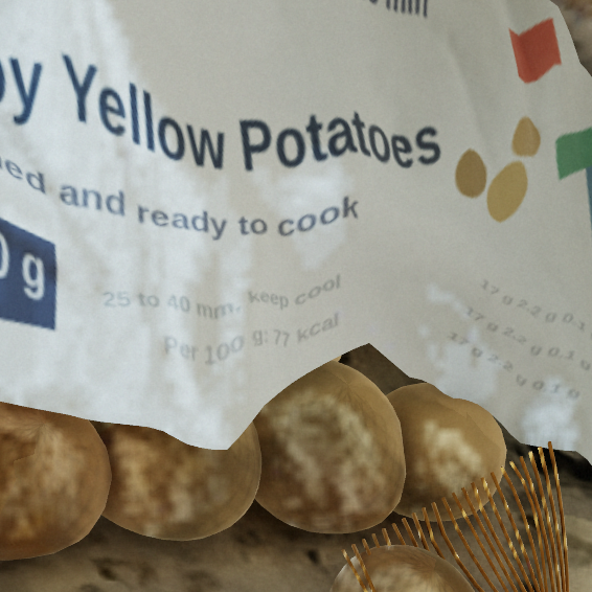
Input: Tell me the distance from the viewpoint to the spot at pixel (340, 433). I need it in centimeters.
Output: 64.8 cm
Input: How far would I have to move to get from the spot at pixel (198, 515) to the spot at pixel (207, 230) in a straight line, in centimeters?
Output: 5.5 cm
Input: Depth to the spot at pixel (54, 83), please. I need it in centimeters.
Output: 61.2 cm
